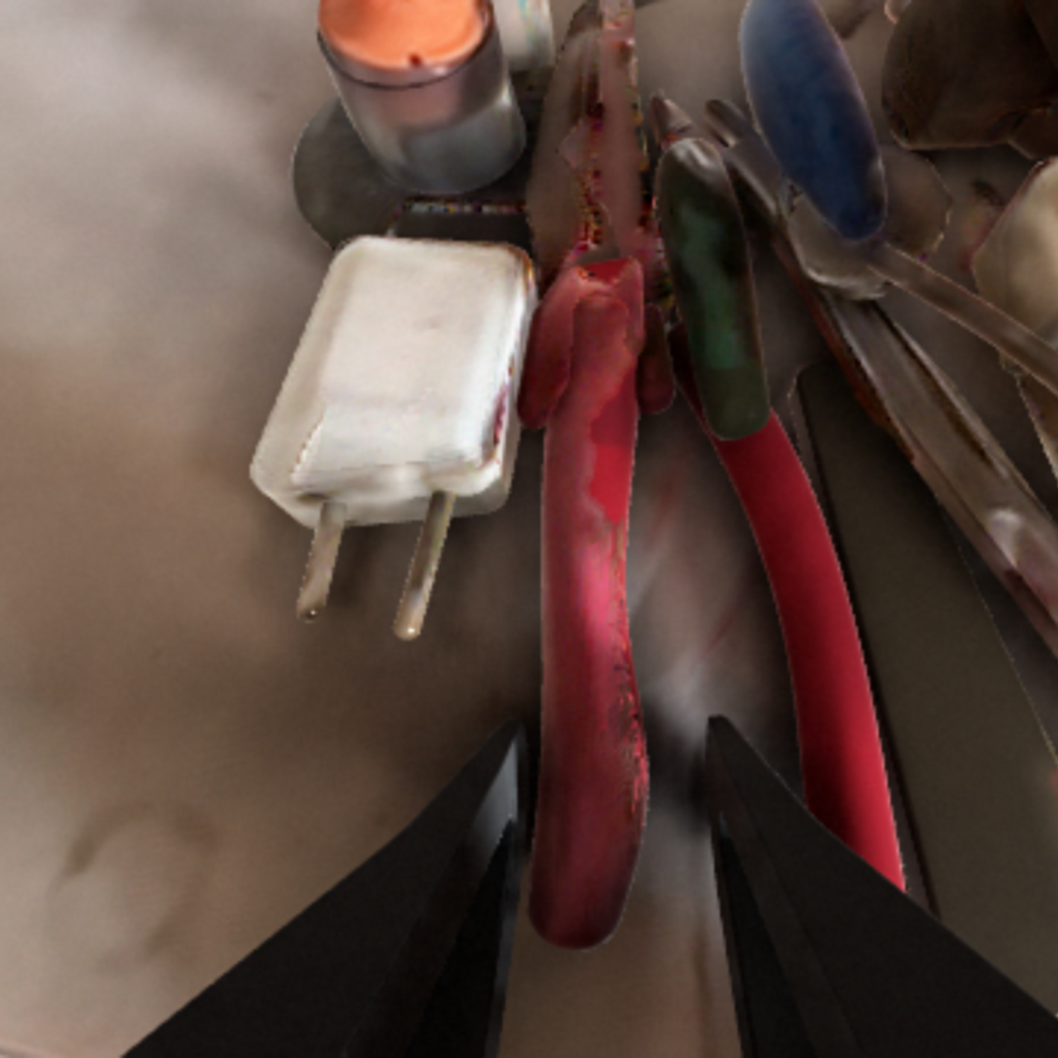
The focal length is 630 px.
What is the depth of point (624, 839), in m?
0.091
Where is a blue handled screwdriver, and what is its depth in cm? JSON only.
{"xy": [806, 86], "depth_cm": 13.3}
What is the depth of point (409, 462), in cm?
11.0
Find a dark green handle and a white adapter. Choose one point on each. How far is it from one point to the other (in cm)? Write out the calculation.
Dark green handle: pixel (736, 371), depth ≈ 11.5 cm
White adapter: pixel (415, 398), depth ≈ 11.5 cm
Offset across the image ≈ 5.9 cm
Depth offset = 11.5 - 11.5 = 0.0 cm
Straight-line distance = sqrt(offset across the image^2 + depth offset^2) = sqrt(5.9^2 + 0.0^2) = 5.9 cm
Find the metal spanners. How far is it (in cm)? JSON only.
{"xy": [950, 448], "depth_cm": 11.8}
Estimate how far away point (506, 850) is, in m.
0.092
